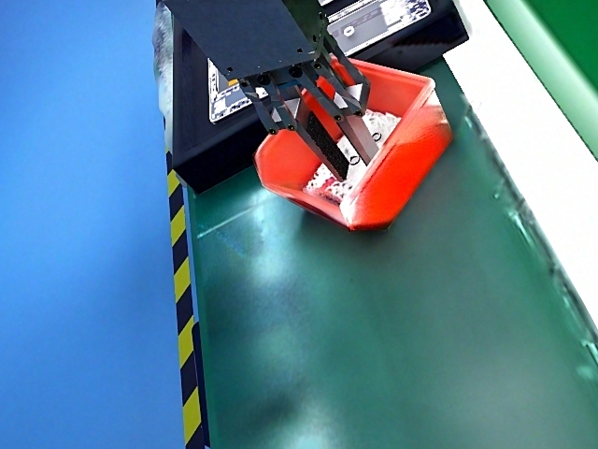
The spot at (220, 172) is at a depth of 74.9cm.
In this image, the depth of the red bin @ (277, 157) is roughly 65.4cm.
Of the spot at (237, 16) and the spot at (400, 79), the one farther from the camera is the spot at (400, 79).
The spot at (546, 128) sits 57.9cm from the camera.
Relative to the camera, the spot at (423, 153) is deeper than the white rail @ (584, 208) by 8.8cm.
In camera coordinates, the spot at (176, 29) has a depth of 89.9cm.
